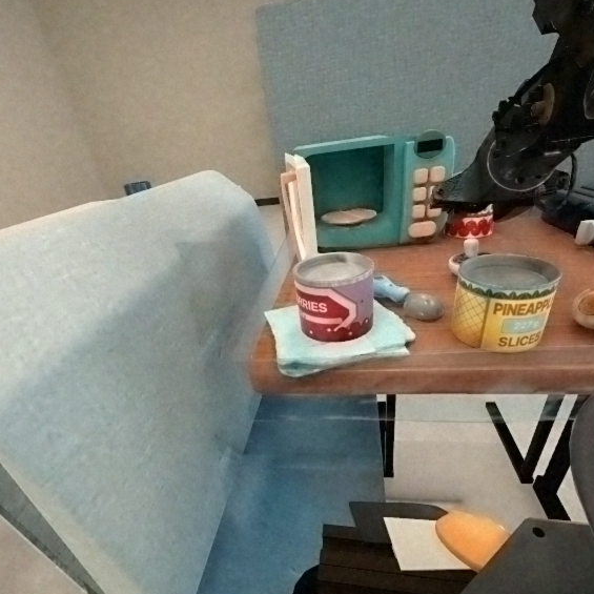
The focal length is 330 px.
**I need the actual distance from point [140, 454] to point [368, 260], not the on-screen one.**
Close to 9.9 in.

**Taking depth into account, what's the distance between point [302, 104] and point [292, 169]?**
Roughly 6.0 in.

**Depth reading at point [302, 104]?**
I'd say 21.2 in.

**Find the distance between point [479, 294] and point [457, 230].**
It's about 11.2 in.

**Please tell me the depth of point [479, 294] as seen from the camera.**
The depth is 9.4 in.

